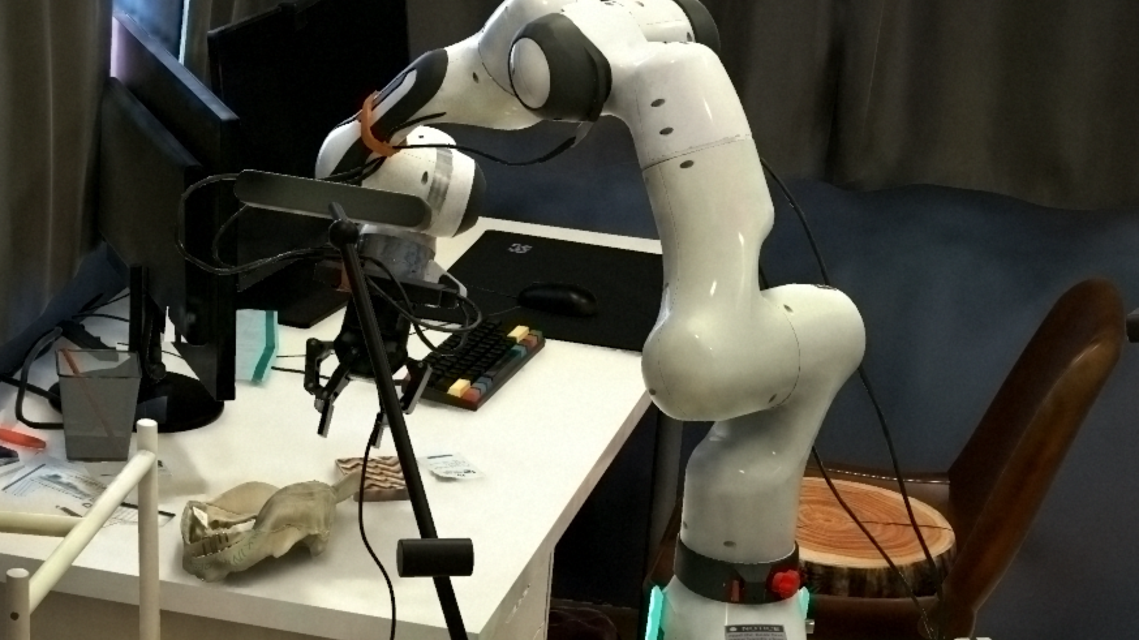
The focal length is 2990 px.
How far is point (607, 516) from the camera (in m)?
4.745
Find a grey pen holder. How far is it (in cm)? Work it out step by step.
Pixel: (107, 420)
Edges: (98, 349), (98, 461)
Span in the image = 461 − 349 = 112 px
Real span ≈ 13.8 cm
Depth = focal length × real span ÷ span in the image = 2990 × 13.8 ÷ 112 = 368.4 cm
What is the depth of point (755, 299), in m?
2.757
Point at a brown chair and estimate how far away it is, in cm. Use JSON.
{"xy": [1064, 383], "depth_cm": 376.1}
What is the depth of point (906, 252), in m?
4.525
